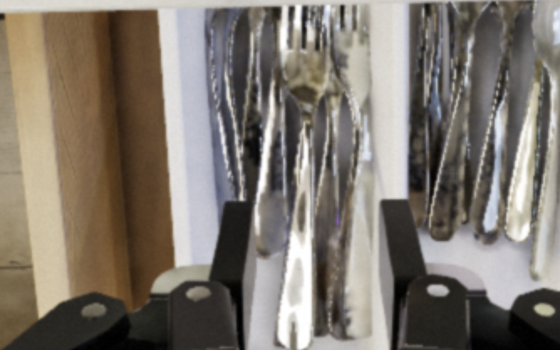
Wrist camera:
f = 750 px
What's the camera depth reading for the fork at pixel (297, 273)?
36.9 centimetres from the camera.
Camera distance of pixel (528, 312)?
Maybe 13.3 centimetres.
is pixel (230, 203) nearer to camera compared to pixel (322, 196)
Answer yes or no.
Yes
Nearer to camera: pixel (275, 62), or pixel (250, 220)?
Pretty sure it's pixel (250, 220).
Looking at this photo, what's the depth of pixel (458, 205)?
I'd say 35.9 centimetres.
